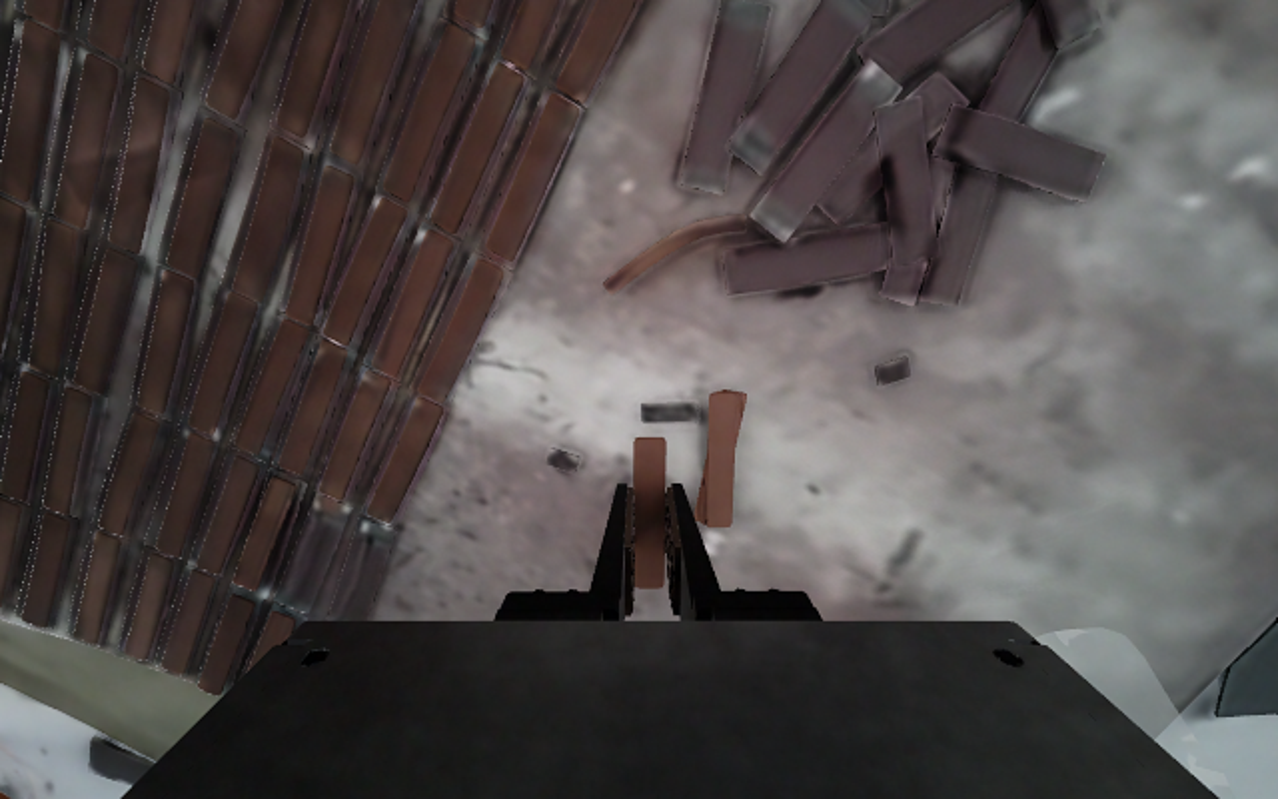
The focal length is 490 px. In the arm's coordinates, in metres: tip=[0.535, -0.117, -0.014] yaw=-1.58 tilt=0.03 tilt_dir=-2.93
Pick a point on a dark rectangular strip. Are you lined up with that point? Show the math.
Dark rectangular strip: at (733, 22)
Going straight down, the gripper lands at: (647, 476)
Error right in the picture ≈ 0.030 m
Error up in the picture ≈ 0.181 m
Picture right, in the arm's axes = (cos(yaw), sin(yaw)) = (cos(-1.58), sin(-1.58)) = (-0.009, -1.000)
Picture up, in the arm's axes = (-sin(yaw), cos(yaw)) = (1.000, -0.009)
Move = error right × picture right + error up × picture up = 0.030 × (-0.009, -1.000) + 0.181 × (1.000, -0.009) = (0.181, -0.032) m
New position = tip + move = (0.535, -0.117) + (0.181, -0.032) = (0.716, -0.149) m
Distance to move = √(0.181² + (-0.032)²) = 0.184 m
Lined up (within 0.02 m)? 0.184 ≥ 0.02, so no
